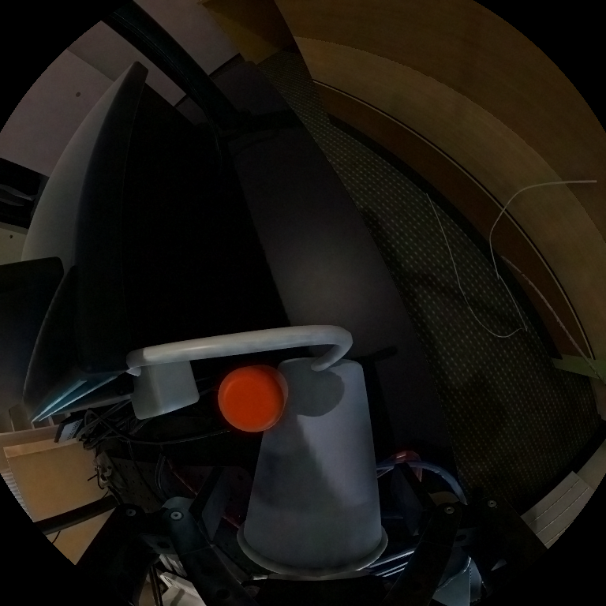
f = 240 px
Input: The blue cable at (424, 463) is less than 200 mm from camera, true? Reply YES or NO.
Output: YES.
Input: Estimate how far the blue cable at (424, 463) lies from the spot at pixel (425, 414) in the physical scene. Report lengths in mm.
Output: ~36 mm.
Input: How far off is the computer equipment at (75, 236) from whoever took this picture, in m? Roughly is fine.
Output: ~0.06 m.
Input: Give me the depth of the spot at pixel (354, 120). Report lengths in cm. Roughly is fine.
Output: ~76 cm.
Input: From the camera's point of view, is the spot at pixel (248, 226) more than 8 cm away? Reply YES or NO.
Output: YES.
